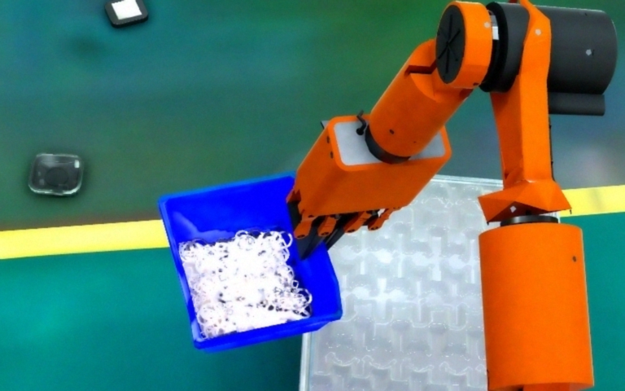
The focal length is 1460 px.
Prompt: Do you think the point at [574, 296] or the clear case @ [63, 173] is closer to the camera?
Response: the point at [574, 296]

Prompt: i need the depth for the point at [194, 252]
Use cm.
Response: 118 centimeters

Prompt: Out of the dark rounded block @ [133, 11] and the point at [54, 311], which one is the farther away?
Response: the dark rounded block @ [133, 11]

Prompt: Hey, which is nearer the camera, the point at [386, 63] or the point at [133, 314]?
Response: the point at [133, 314]

